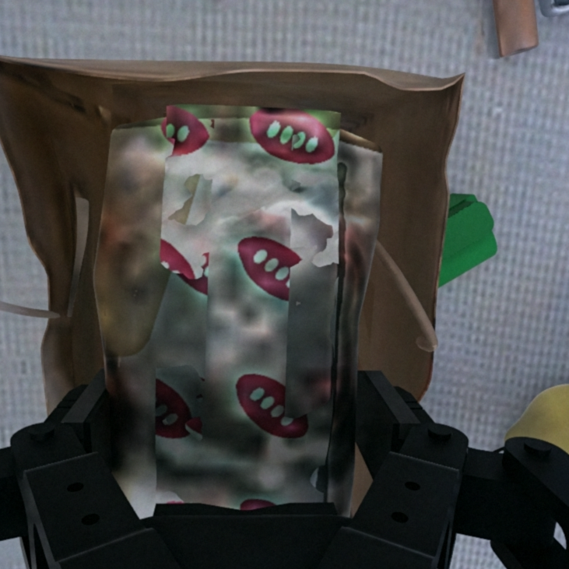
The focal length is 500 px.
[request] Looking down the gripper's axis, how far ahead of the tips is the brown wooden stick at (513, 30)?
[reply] Around 27.1 centimeters forward.
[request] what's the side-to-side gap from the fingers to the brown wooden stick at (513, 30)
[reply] Best guess: 21.1 centimeters right.
